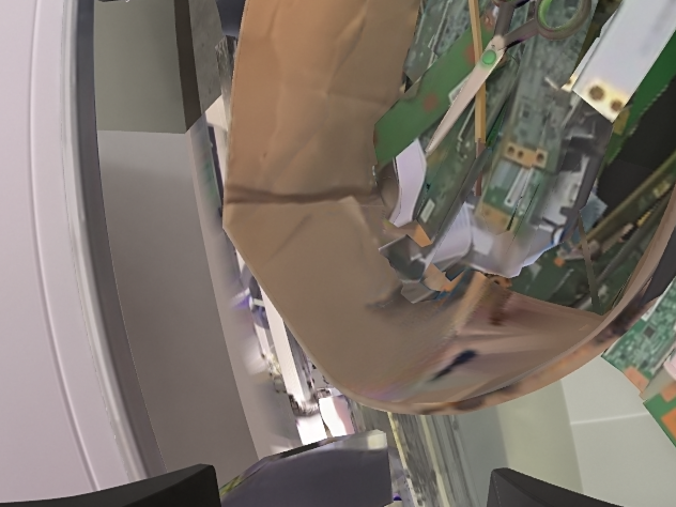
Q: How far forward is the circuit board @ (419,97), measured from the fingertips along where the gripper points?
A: 25 cm forward.
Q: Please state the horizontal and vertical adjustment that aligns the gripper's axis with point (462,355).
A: It's 5 cm right and 3 cm down.
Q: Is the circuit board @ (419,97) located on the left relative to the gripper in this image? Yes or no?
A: no
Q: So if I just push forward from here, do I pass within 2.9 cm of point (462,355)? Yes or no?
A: no
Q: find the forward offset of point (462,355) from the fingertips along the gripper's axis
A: 15 cm from the fingertips.
